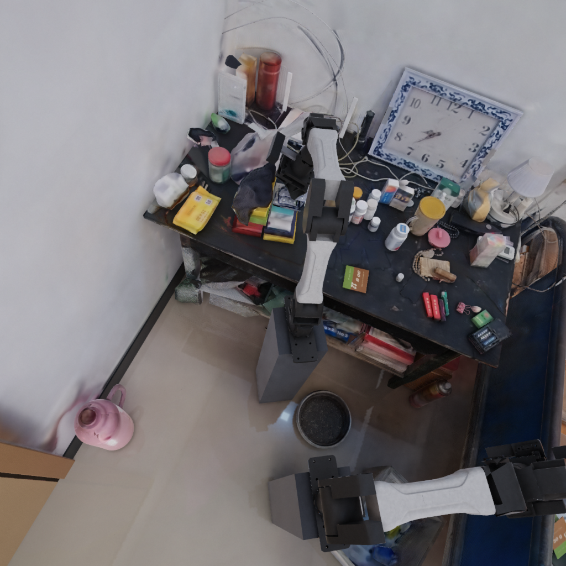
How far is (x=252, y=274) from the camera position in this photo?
1460mm

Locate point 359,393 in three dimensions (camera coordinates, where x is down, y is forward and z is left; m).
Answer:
(0.483, 1.851, -0.334)

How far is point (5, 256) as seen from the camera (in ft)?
2.74

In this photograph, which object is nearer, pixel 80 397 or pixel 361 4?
pixel 361 4

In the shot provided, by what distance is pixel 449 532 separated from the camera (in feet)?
4.01

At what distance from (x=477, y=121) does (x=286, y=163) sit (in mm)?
662

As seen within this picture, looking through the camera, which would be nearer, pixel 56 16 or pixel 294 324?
pixel 56 16

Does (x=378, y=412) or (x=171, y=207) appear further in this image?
(x=378, y=412)

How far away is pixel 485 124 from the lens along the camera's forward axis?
1.34m

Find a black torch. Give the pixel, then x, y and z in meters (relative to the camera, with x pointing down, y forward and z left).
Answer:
(361,141), at (-0.505, 1.513, -0.281)

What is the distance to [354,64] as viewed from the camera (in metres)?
1.37

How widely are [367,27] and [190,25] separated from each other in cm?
51.9

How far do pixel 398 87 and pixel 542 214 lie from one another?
0.73 meters

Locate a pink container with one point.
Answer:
(89, 424)

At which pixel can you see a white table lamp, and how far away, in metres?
[524,174], 1.306 metres

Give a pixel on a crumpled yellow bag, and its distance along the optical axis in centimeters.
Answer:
(487, 191), 138.5 centimeters

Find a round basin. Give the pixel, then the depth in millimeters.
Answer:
(330, 414), 1792 millimeters

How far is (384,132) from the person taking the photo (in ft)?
4.81

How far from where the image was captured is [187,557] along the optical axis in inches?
59.34

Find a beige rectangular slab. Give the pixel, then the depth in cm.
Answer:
(425, 270), 133.9 cm

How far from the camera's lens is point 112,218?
116.6 centimetres

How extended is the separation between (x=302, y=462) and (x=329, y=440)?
0.14 metres

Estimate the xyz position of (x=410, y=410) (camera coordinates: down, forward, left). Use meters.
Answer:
(0.556, 1.846, -0.556)
